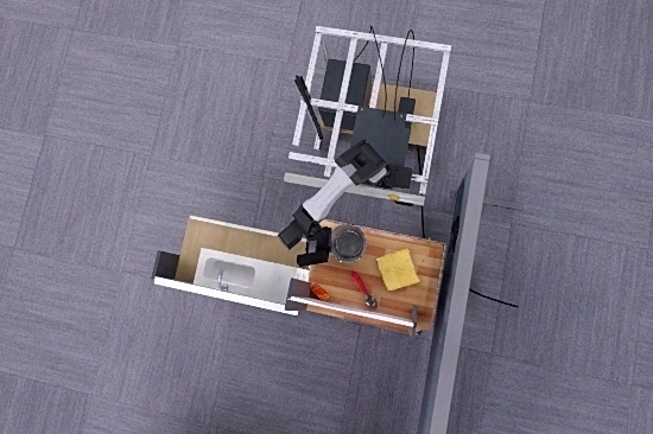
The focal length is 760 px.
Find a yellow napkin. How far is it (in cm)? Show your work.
Location: (393, 269)
Opposite edges: (391, 253), (403, 286)
Span in pixels = sqrt((403 - 391)**2 + (286 - 253)**2) = 35 px
True span ~ 10.7 cm
Depth = focal length * true span / span in pixels = 760 * 10.7 / 35 = 232.3 cm
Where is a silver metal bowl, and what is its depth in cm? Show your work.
Location: (346, 247)
Opposite edges: (349, 224), (349, 263)
Span in pixels = 263 - 224 = 39 px
True span ~ 12.2 cm
Depth = focal length * true span / span in pixels = 760 * 12.2 / 39 = 237.7 cm
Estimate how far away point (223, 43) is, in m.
3.315
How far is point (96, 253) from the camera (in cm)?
319.7
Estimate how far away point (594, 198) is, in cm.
293.0
